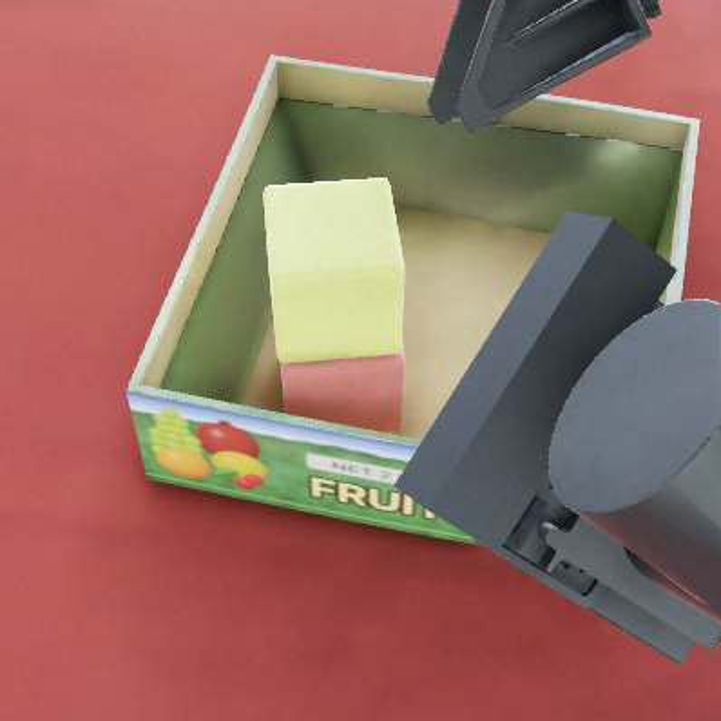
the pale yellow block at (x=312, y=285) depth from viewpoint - 57 centimetres
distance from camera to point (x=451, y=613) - 60 centimetres
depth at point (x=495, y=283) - 73 centimetres
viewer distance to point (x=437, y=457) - 34 centimetres
